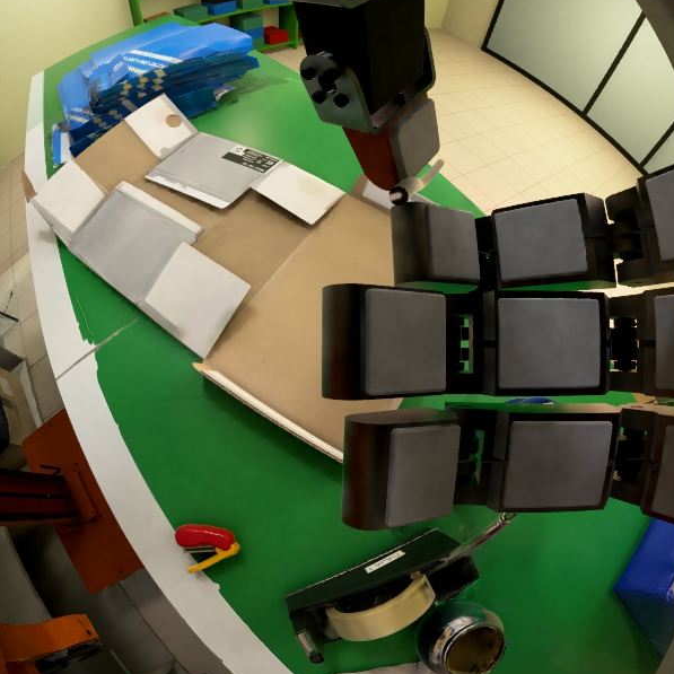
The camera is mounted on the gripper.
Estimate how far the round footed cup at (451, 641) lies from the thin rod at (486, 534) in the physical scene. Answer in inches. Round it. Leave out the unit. 5
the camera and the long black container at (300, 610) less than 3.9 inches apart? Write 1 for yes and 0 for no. 0
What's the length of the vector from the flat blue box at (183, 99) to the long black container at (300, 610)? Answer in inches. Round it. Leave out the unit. 30
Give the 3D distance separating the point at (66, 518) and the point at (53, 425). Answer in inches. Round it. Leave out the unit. 14
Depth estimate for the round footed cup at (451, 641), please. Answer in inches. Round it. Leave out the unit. 8
